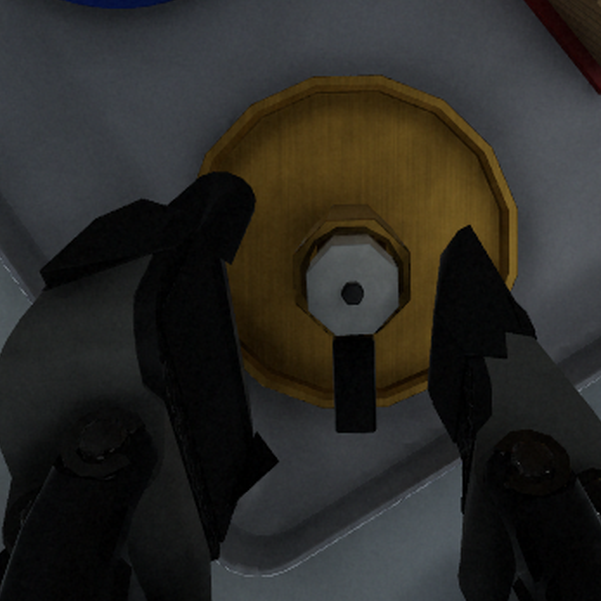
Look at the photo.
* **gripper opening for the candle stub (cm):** 1.6
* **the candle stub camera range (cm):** 12.3
